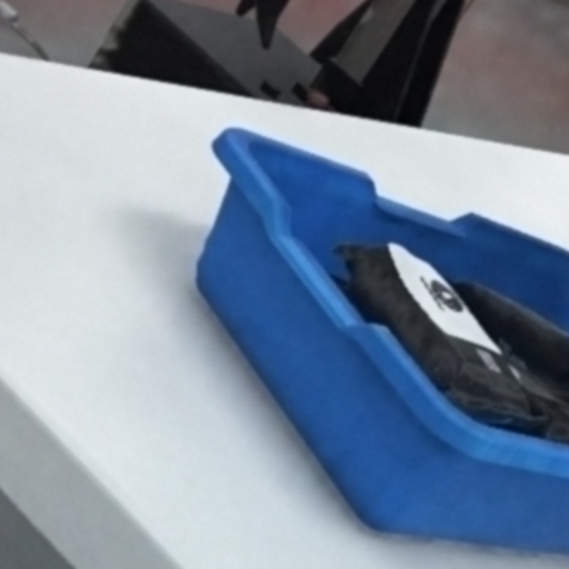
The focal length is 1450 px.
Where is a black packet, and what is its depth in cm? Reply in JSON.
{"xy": [393, 280], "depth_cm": 72.7}
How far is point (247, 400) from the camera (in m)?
0.679
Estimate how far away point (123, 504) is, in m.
0.551
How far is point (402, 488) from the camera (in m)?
0.633
